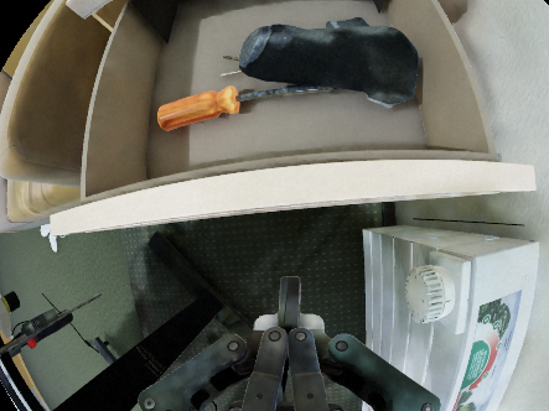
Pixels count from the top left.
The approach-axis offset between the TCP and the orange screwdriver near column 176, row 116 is twelve centimetres.
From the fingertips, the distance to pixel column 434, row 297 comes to fourteen centimetres.
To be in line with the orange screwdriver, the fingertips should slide twelve centimetres to the left.
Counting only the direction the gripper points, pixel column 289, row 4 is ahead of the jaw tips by twenty-three centimetres.
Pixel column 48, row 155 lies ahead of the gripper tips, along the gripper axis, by seven centimetres.
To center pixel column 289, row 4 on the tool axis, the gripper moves one centimetre to the left and twenty-five centimetres up.
